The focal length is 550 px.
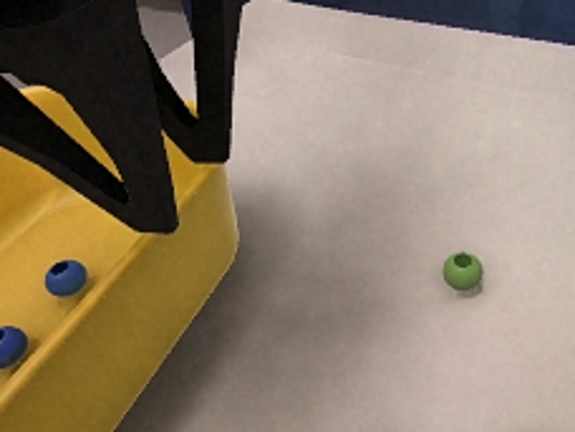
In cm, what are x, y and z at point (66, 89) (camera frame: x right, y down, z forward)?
(-4.3, -2.6, 11.7)

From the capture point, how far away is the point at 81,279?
0.293 meters

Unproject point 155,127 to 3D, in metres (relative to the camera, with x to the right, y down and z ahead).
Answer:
(-0.031, -0.022, 0.138)

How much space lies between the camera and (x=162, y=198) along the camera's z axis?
0.508 ft

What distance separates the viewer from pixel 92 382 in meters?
0.214

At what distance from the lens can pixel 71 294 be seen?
0.294 metres

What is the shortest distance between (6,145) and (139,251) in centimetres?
7.0

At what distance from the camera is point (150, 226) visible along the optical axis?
168mm

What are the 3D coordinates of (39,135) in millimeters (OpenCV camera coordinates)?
(-61, -21, 152)

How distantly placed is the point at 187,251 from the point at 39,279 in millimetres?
108

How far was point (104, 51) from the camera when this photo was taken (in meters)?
0.111

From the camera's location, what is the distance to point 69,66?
109 mm

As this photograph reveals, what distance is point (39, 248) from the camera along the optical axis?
33.0 centimetres

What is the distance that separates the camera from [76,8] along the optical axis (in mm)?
103

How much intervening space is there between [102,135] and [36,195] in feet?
0.797
